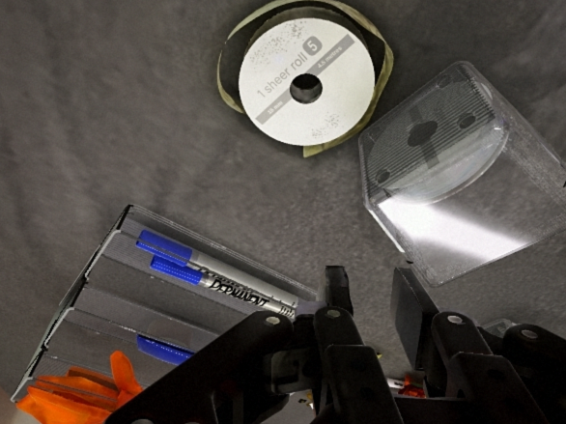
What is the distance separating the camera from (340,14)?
0.231m

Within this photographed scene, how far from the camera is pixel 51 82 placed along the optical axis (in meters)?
0.264

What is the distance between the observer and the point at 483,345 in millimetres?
108

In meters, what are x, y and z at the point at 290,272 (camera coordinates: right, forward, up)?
(0.007, 0.406, -0.062)

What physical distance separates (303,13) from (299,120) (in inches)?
2.45

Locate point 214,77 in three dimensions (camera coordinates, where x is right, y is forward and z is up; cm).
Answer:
(-4.4, 25.9, 8.8)

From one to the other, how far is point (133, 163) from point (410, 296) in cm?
24.3

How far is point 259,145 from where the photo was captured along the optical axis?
29.4 cm

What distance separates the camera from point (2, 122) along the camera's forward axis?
286 mm

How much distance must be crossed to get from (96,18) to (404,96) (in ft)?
0.651

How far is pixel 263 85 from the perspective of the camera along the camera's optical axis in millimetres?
242

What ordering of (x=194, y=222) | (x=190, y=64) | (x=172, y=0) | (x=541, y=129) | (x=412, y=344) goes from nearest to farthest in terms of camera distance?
(x=412, y=344), (x=172, y=0), (x=190, y=64), (x=541, y=129), (x=194, y=222)

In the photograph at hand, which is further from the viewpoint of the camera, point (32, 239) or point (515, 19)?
point (32, 239)

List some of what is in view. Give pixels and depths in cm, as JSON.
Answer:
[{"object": "clear plastic container", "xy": [490, 168], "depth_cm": 19.9}, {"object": "orange cloth", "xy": [73, 421], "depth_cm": 36.8}, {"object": "ribbon spool", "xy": [285, 39], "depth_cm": 22.2}]

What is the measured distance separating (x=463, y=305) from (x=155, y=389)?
0.425m

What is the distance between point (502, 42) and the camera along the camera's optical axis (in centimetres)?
24.2

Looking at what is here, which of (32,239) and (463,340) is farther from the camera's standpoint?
(32,239)

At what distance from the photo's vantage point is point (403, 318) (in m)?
0.150
